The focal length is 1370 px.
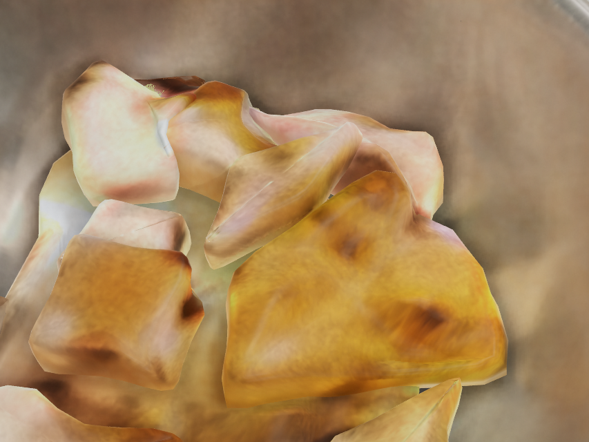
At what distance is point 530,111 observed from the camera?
39.6 cm

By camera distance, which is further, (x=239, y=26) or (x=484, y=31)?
(x=239, y=26)

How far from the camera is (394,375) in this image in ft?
1.212

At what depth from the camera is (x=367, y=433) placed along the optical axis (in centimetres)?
36.3

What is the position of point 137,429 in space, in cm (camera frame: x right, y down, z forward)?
(-4.2, 5.6, 36.5)

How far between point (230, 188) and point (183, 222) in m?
0.018

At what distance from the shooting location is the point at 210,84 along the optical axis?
41.6cm

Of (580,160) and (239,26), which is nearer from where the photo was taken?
(580,160)

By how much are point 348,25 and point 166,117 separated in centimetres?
6.7

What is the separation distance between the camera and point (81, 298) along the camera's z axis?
36.7cm

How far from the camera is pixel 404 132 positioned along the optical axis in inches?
16.15

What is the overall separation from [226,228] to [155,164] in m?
0.031

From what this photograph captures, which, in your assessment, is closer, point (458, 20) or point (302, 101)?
point (458, 20)

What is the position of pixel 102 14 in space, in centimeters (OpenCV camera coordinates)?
(-6.0, -6.5, 42.7)

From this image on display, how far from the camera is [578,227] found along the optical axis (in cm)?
38.0

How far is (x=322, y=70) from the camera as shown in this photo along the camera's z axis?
1.424ft

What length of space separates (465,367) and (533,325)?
0.027 meters

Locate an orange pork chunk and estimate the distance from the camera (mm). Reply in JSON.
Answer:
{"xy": [110, 294], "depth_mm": 367}
